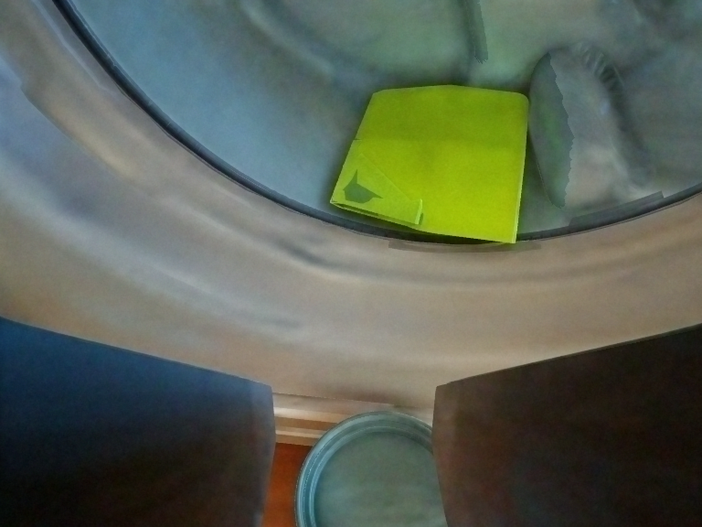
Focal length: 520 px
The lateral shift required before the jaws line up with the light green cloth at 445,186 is 3 cm right.
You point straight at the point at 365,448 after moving 0 cm right and 9 cm down.
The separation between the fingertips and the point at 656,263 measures 14 cm.
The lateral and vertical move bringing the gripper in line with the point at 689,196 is 11 cm right and 0 cm up.
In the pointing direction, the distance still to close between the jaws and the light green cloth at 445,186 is 12 cm.
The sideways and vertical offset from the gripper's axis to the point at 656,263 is 10 cm right and 2 cm down.
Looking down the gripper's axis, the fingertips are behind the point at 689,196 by 10 cm.
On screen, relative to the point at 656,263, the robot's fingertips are lower.
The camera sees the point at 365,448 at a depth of 20 cm.
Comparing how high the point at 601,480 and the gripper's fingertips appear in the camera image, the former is lower.
